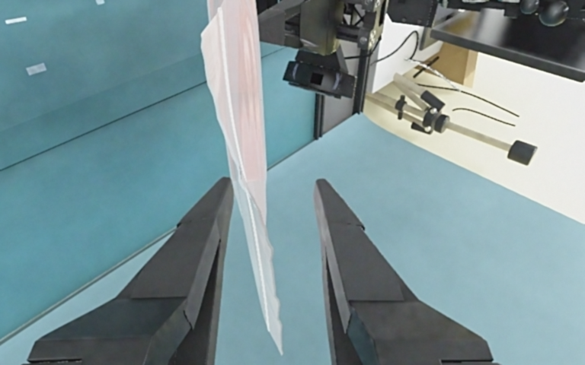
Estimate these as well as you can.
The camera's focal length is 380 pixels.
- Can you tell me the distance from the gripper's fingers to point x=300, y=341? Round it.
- ~0.44 metres
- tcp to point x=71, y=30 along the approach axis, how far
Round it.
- ~0.29 metres
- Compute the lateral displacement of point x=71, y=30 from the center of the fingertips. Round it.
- left: 0.22 metres
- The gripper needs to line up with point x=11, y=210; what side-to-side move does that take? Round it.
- left: 0.32 metres
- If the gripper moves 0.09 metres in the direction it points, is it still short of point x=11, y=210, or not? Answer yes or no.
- yes
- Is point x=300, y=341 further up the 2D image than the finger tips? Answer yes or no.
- no
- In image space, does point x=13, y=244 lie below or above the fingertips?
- below
